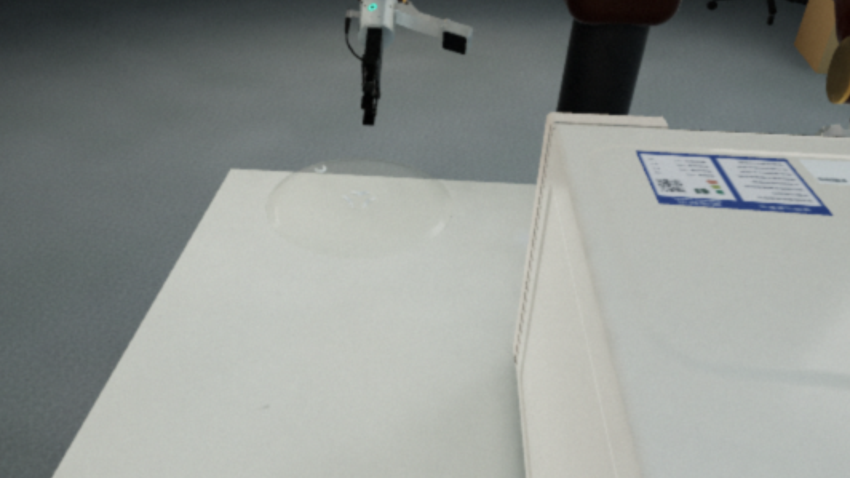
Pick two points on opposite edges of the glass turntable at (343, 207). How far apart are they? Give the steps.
True size ≈ 23.9 cm
Endpoints: (265, 207), (452, 207)
Size in pixels = 452 - 265 = 187 px
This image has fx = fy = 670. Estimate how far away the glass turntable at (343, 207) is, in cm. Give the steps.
Depth = focal length * true size / size in pixels = 670 * 23.9 / 187 = 85.6 cm
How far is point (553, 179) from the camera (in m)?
0.467
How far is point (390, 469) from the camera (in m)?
0.535
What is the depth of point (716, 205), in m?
0.386
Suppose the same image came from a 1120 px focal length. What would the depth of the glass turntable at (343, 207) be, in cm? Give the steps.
Depth = focal length * true size / size in pixels = 1120 * 23.9 / 187 = 143.1 cm
